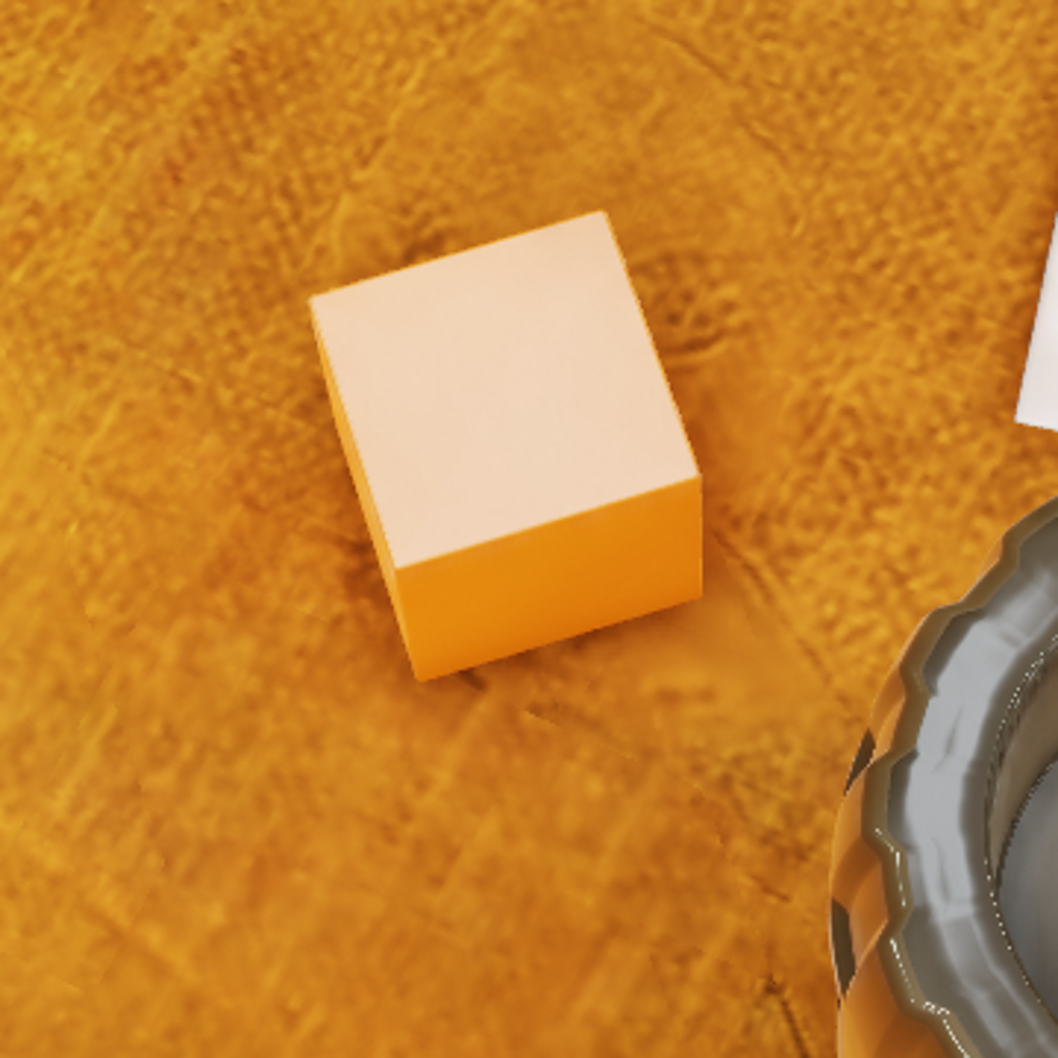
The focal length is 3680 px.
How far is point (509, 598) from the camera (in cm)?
29.8
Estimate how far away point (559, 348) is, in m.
0.293
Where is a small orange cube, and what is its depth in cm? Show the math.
Location: (489, 459)
Edge pixels: (458, 252), (574, 634)
Span in pixels = sqrt((574 - 458)**2 + (634 - 252)**2) = 399 px
True span ~ 3.4 cm
Depth = focal length * true span / span in pixels = 3680 * 3.4 / 399 = 31.4 cm
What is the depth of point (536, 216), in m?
0.328
